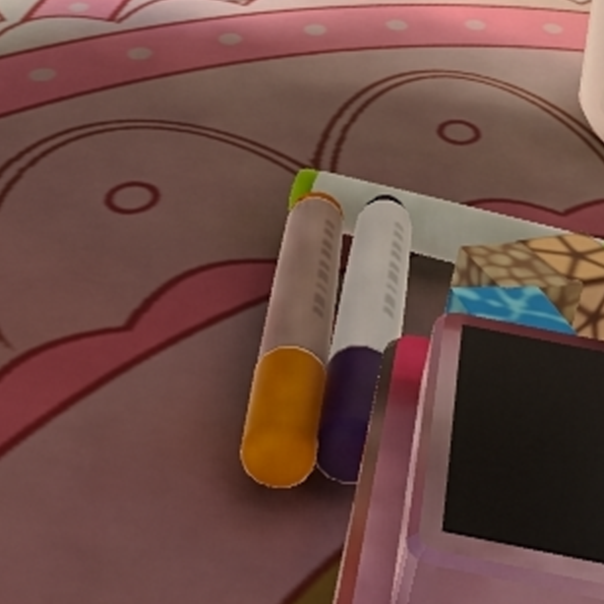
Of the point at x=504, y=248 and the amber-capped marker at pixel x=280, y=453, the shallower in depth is the amber-capped marker at pixel x=280, y=453.
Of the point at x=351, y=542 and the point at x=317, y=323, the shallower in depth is the point at x=351, y=542.
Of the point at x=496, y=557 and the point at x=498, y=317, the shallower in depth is the point at x=496, y=557.
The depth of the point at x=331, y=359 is 27.3 cm.
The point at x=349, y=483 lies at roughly 25.4 cm from the camera.
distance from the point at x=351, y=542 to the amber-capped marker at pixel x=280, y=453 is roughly 10.2 cm
